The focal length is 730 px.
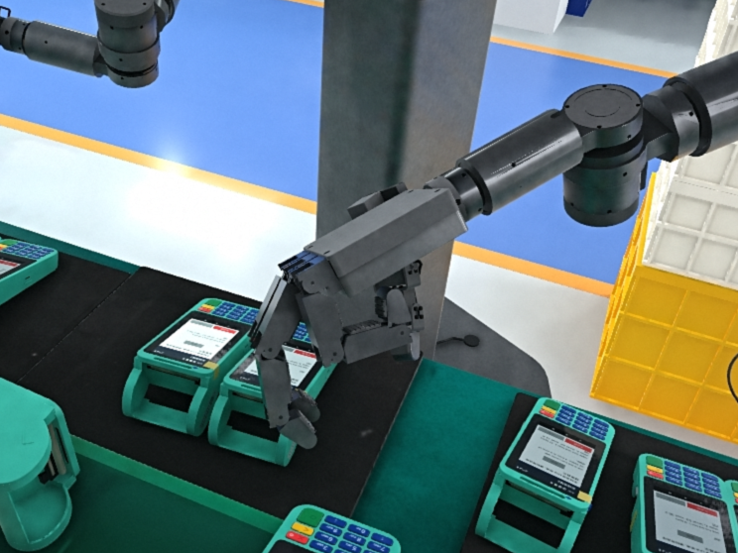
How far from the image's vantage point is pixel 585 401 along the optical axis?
68.26 inches

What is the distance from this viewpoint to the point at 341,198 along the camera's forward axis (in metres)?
0.893

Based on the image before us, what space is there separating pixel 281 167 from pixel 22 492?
6.854 feet

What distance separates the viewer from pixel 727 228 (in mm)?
1416

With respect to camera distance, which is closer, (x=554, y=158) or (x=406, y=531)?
(x=554, y=158)

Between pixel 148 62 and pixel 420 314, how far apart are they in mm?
495

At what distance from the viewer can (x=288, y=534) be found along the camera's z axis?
450mm

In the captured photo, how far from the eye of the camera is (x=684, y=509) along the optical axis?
597 millimetres

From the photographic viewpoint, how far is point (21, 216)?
2.163m

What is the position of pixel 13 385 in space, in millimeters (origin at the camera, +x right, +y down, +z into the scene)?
(-229, 70, 467)

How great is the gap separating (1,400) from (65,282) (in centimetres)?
39.0

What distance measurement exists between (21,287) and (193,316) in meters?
0.200

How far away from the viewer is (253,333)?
1.828 ft

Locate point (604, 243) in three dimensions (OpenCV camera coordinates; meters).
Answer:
(0.736, -0.104, 2.281)

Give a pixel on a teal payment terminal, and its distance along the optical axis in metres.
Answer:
[31, 425], 0.444 metres

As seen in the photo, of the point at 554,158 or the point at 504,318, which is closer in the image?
the point at 554,158

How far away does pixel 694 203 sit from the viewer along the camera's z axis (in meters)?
1.413

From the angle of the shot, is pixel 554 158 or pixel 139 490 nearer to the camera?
pixel 139 490
